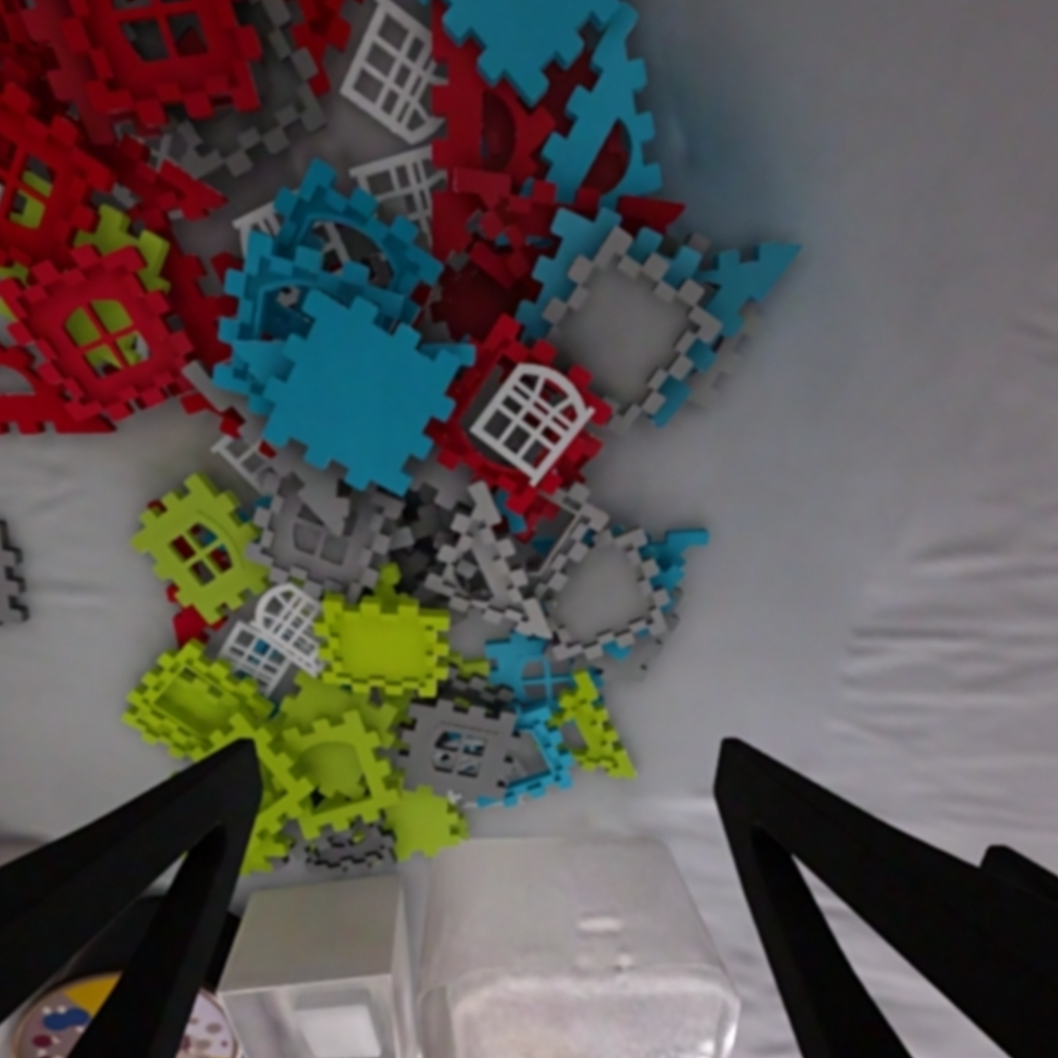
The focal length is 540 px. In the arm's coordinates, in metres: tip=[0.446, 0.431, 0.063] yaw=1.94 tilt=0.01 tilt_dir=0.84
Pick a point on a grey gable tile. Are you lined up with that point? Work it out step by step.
Grey gable tile: at (501, 588)
Going straight down, the gripper lands at: (486, 554)
Error right in the picture: about 0.005 m
Error up in the picture: about -0.015 m
Picture right, in the arm's axes = (cos(yaw), sin(yaw)) = (cos(1.94), sin(1.94)) = (-0.361, 0.933)
Picture up, in the arm's axes = (-sin(yaw), cos(yaw)) = (-0.933, -0.361)
Move = error right * picture right + error up * picture up = 0.005 * (-0.361, 0.933) + (-0.015) * (-0.933, -0.361) = (0.012, 0.010) m
Target = tip + move = (0.446, 0.431) + (0.012, 0.010) = (0.458, 0.441) m
Distance to move = sqrt(0.012^2 + 0.010^2) = 0.016 m
Lined up (within 0.02 m)? 0.016 < 0.02, so yes
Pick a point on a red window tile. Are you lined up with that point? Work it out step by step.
Red window tile: at (35, 307)
Going straight down, the gripper lands at: (486, 554)
Error right in the picture: about -0.154 m
Error up in the picture: about 0.089 m
Picture right, in the arm's axes = (cos(yaw), sin(yaw)) = (cos(1.94), sin(1.94)) = (-0.361, 0.933)
Picture up, in the arm's axes = (-sin(yaw), cos(yaw)) = (-0.933, -0.361)
Move = error right * picture right + error up * picture up = -0.154 * (-0.361, 0.933) + 0.089 * (-0.933, -0.361) = (-0.027, -0.176) m
Target = tip + move = (0.446, 0.431) + (-0.027, -0.176) = (0.419, 0.255) m
Distance to move = sqrt((-0.027)^2 + (-0.176)^2) = 0.178 m
Lined up (within 0.02 m)? 0.178 >= 0.02, so no
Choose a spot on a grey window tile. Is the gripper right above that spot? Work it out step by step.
Grey window tile: at (425, 773)
Going straight down, the gripper lands at: (486, 554)
Error right in the picture: about -0.030 m
Error up in the picture: about -0.115 m
Picture right, in the arm's axes = (cos(yaw), sin(yaw)) = (cos(1.94), sin(1.94)) = (-0.361, 0.933)
Picture up, in the arm's axes = (-sin(yaw), cos(yaw)) = (-0.933, -0.361)
Move = error right * picture right + error up * picture up = -0.030 * (-0.361, 0.933) + (-0.115) * (-0.933, -0.361) = (0.118, 0.014) m
Target = tip + move = (0.446, 0.431) + (0.118, 0.014) = (0.564, 0.445) m
Distance to move = sqrt(0.118^2 + 0.014^2) = 0.119 m
Lined up (within 0.02 m)? 0.119 >= 0.02, so no
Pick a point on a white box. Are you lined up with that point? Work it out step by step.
White box: at (251, 997)
Going straight down, the gripper lands at: (486, 554)
Error right in the picture: about -0.130 m
Error up in the picture: about -0.258 m
Picture right, in the arm's axes = (cos(yaw), sin(yaw)) = (cos(1.94), sin(1.94)) = (-0.361, 0.933)
Picture up, in the arm's axes = (-sin(yaw), cos(yaw)) = (-0.933, -0.361)
Move = error right * picture right + error up * picture up = -0.130 * (-0.361, 0.933) + (-0.258) * (-0.933, -0.361) = (0.288, -0.028) m
Target = tip + move = (0.446, 0.431) + (0.288, -0.028) = (0.734, 0.403) m
Distance to move = sqrt(0.288^2 + (-0.028)^2) = 0.289 m
Lined up (within 0.02 m)? 0.289 >= 0.02, so no
